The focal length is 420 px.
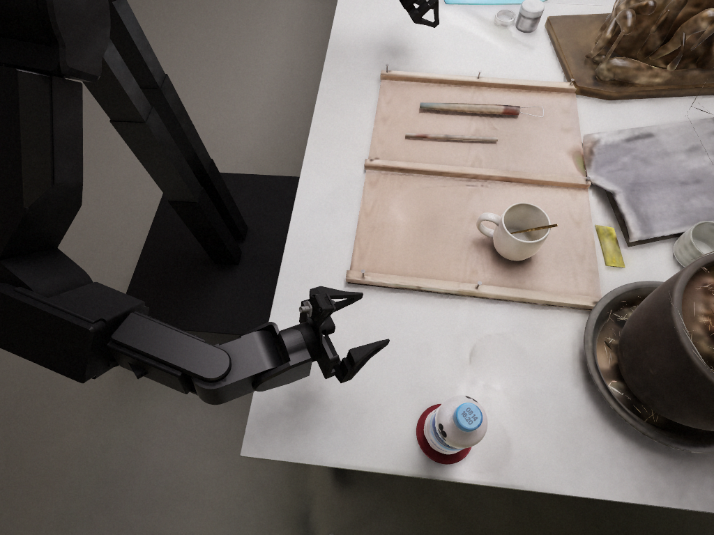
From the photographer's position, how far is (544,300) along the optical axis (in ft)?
2.422

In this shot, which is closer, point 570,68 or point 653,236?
point 653,236

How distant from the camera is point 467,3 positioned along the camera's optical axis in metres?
1.148

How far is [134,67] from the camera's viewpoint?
2.689 feet

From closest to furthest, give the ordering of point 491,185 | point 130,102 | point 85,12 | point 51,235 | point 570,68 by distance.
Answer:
point 85,12 → point 51,235 → point 130,102 → point 491,185 → point 570,68

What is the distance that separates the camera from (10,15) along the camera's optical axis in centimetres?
42.5

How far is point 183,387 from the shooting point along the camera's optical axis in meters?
0.532

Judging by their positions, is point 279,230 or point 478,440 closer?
point 478,440

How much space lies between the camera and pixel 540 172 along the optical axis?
883 mm

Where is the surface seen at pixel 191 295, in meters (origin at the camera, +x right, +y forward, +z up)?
(-0.524, 1.324, -0.089)

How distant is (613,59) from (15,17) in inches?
42.17

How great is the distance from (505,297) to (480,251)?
10.5 cm

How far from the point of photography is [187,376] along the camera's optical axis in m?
0.528

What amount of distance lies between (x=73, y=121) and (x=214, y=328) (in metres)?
0.856

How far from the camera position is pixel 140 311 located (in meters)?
0.565

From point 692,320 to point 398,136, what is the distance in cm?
64.0

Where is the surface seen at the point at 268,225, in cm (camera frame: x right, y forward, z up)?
(-30.2, 143.0, 14.4)
